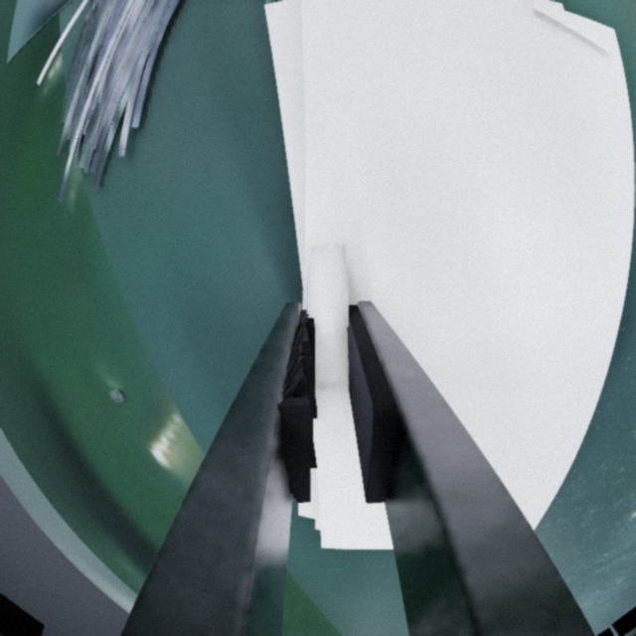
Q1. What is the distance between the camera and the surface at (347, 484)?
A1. 0.106 m

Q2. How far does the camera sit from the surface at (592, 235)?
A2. 0.068 m

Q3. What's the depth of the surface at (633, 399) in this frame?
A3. 0.083 m

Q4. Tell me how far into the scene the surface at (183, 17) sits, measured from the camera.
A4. 0.082 m

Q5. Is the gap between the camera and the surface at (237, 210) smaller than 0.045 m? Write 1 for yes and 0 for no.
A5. 0

